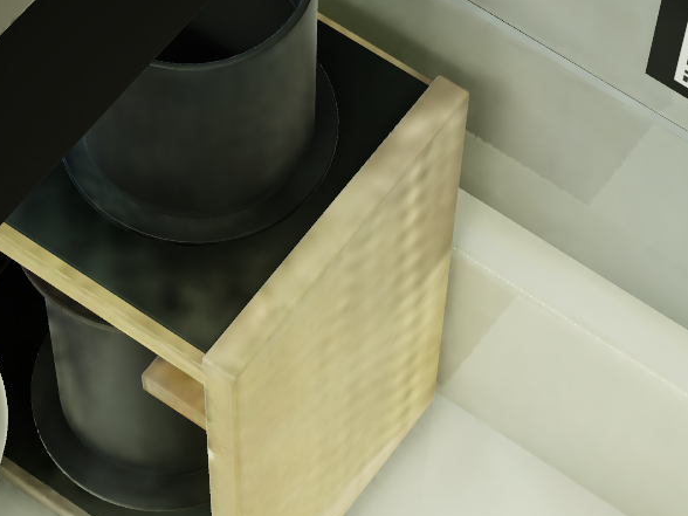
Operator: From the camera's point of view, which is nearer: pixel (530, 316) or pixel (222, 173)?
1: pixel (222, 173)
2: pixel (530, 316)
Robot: 1
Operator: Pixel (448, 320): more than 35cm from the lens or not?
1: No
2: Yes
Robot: 2
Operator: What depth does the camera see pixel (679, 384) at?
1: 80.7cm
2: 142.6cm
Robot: 1
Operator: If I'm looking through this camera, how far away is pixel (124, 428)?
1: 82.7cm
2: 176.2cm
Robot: 1
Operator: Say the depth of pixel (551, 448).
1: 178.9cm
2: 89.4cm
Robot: 2
